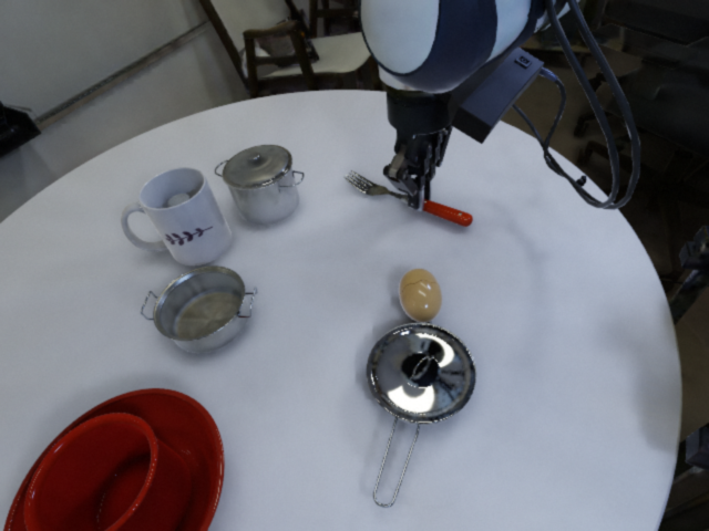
distance the lid @ column 402, row 373 and the spot at column 202, row 37
71.1 inches

How far is the open steel pot @ column 201, row 309 from me, looking through this camera?
19.5 inches

Where along the depth axis is the white mug @ column 193, row 224, counting from the camera?
19.6 inches

Tell me which of the spot at column 655, row 3 and the lid @ column 402, row 373 sits nearer to the lens.
The lid @ column 402, row 373

Is the fork @ column 429, row 206 out past 30 inches from the camera?
No

please estimate depth for the spot at column 606, row 347
16.1 inches

Could you estimate how far the spot at column 202, row 37 is from the camera?
67.2 inches

Could you estimate how far the spot at column 587, row 451 is from the camera?
13.8 inches

